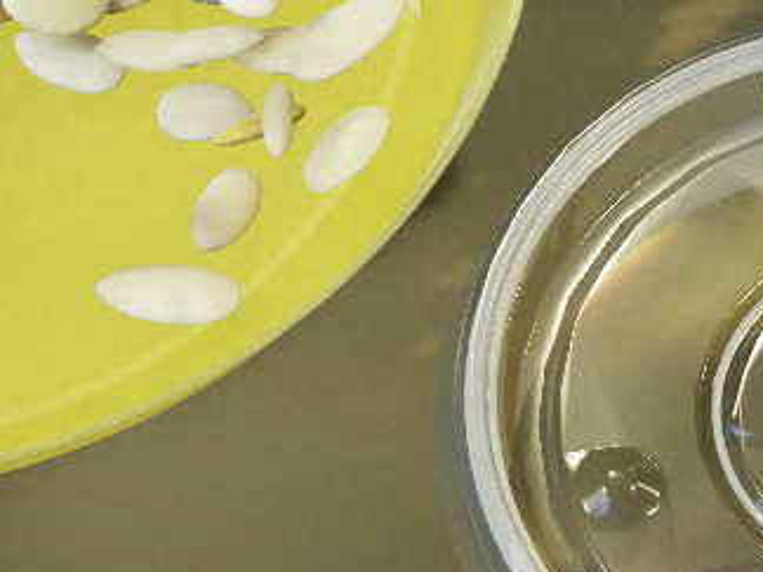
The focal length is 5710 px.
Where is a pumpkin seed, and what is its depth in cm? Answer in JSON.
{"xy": [217, 290], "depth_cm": 75.0}
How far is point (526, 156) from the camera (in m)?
0.77
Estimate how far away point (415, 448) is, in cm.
74.4
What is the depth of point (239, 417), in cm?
74.6
